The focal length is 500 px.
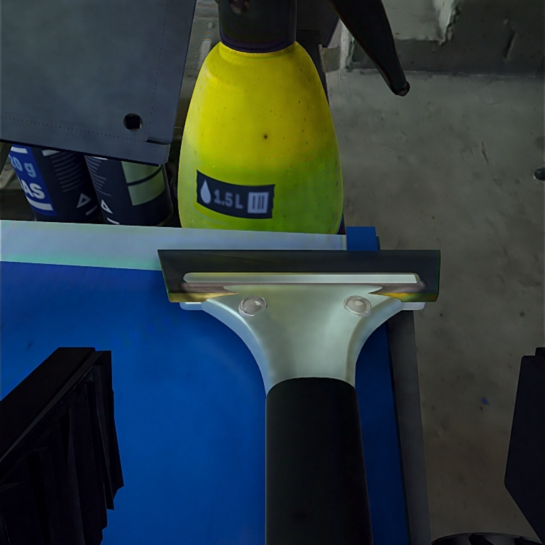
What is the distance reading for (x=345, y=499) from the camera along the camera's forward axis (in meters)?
0.118

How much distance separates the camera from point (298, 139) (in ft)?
1.137

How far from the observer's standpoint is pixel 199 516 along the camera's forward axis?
15.0 centimetres

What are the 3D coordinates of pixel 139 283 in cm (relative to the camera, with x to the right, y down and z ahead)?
(-5.6, 0.5, 21.3)

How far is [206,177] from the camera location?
14.35 inches

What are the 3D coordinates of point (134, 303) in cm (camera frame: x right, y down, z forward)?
(-5.6, 1.3, 20.6)

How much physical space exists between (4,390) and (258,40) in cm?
24.9

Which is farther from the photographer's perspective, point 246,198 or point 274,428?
point 246,198

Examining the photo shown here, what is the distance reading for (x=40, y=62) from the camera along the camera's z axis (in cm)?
11.0

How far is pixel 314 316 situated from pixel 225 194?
0.213 m

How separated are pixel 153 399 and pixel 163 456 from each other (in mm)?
21

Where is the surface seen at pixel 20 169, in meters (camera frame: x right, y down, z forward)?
(-0.216, -0.088, 0.431)

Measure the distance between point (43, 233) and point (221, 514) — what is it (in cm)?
15.5

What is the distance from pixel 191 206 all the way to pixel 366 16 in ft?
0.593

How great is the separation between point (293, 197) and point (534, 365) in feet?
0.952

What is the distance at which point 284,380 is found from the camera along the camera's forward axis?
144 mm

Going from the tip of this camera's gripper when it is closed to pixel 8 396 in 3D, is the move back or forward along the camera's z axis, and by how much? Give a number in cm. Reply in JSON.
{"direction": "back", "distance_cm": 2.0}

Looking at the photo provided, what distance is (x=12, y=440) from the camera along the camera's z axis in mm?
62

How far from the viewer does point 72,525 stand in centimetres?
7.1

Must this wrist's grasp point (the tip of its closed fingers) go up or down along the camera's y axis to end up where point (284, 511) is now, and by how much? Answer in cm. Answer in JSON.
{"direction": "down", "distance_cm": 2.9}

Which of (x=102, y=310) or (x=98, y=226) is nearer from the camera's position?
(x=102, y=310)

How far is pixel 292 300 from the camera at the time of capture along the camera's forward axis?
0.176 meters

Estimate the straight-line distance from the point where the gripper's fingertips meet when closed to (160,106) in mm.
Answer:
81

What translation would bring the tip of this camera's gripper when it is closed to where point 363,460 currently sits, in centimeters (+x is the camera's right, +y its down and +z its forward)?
(1.6, 2.1, 3.8)

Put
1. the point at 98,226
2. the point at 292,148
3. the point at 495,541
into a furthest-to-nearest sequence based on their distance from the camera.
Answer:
the point at 495,541
the point at 292,148
the point at 98,226

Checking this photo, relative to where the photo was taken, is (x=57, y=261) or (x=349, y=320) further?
(x=57, y=261)

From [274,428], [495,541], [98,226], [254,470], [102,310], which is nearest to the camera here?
[274,428]
